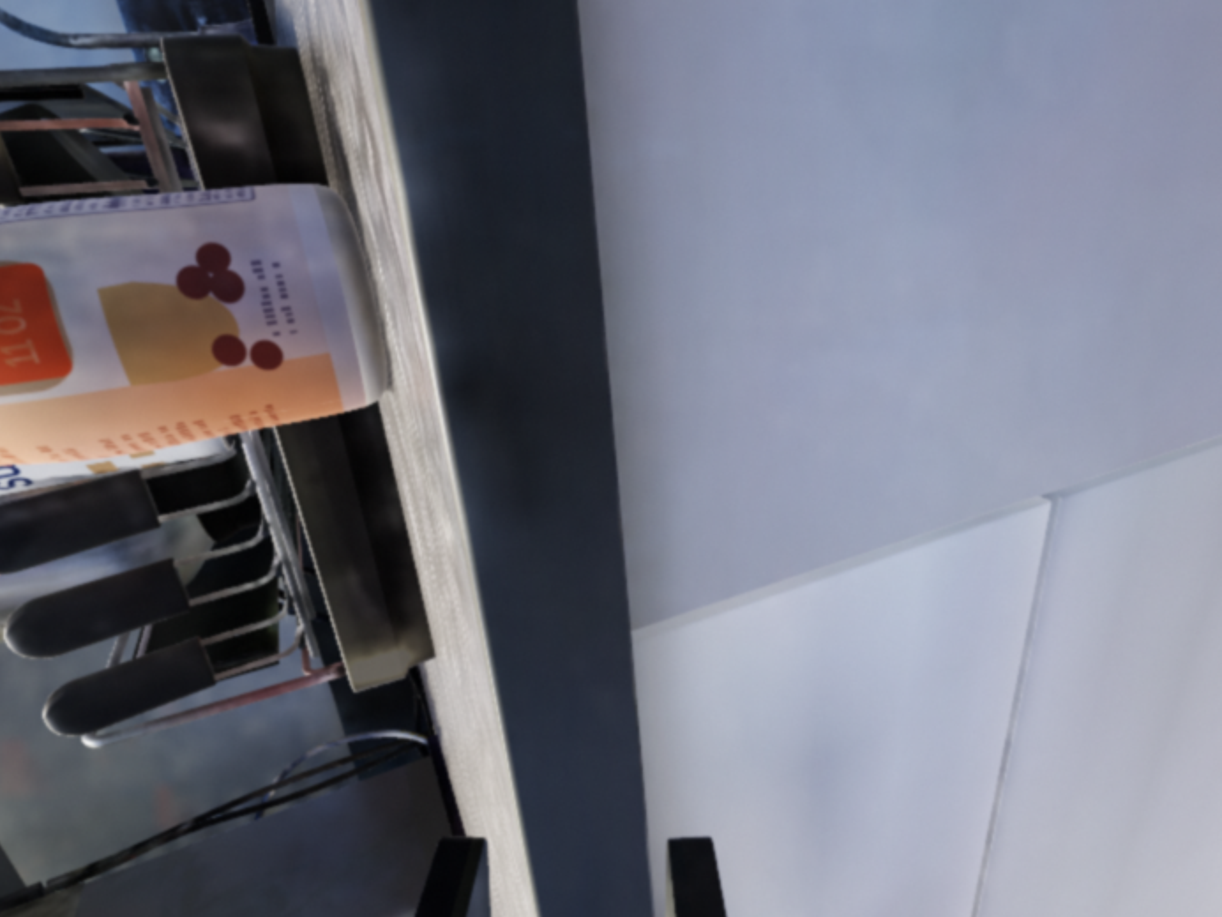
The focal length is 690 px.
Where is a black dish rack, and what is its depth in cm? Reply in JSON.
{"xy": [331, 486], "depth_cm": 31.2}
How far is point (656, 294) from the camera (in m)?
0.161
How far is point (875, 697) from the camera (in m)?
0.247
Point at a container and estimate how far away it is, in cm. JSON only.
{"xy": [62, 292], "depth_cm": 17.1}
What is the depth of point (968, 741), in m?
0.282
